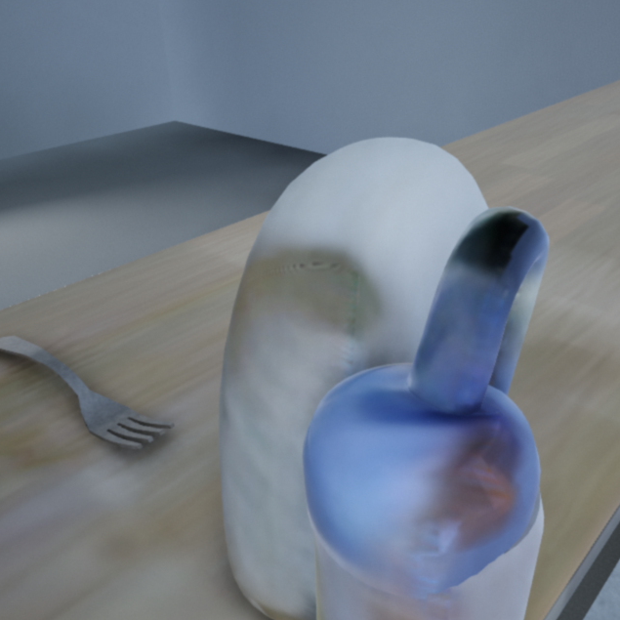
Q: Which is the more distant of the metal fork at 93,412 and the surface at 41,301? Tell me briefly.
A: The surface at 41,301 is deeper.
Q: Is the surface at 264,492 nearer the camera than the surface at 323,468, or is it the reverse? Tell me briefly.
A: the surface at 323,468
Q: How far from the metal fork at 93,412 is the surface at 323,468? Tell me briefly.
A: The distance is about 23.7 cm.
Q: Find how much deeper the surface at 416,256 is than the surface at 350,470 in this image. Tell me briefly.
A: 5.1 cm.
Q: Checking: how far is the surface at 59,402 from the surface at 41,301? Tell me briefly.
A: Roughly 13.6 cm.
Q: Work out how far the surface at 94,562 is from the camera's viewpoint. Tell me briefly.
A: Maybe 25.2 cm.
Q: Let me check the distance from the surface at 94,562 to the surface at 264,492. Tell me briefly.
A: Roughly 10.4 cm.
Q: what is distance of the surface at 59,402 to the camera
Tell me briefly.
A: Maybe 34.7 cm.
